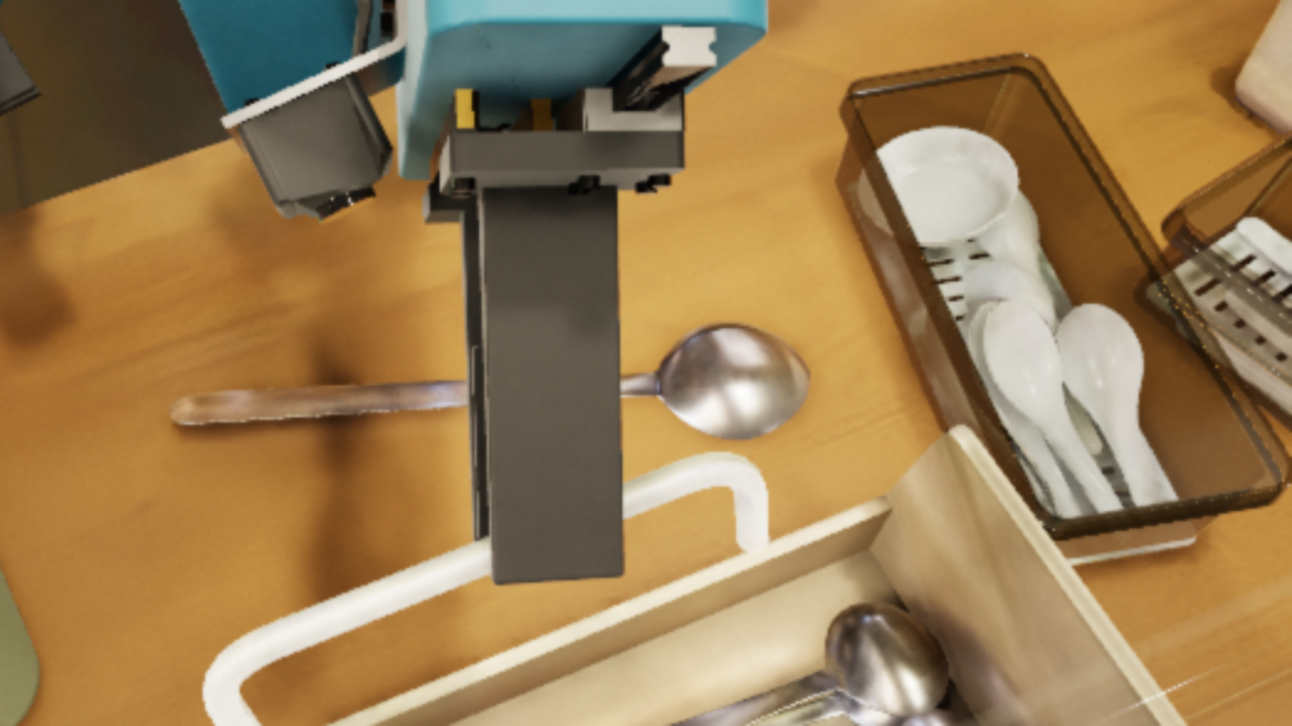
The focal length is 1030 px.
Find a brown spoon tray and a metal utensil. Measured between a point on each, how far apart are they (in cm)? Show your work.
Brown spoon tray: pixel (910, 332), depth ≈ 52.6 cm
Metal utensil: pixel (749, 386), depth ≈ 50.9 cm
Difference in the image plane ≈ 9.0 cm
Depth difference = 52.6 - 50.9 = 1.7 cm
Total distance = sqrt(difference in the image plane^2 + depth difference^2) = sqrt(9.0^2 + 1.7^2) = 9.2 cm
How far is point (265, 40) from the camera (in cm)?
85.9
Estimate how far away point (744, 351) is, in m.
0.514
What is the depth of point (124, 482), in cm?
53.6
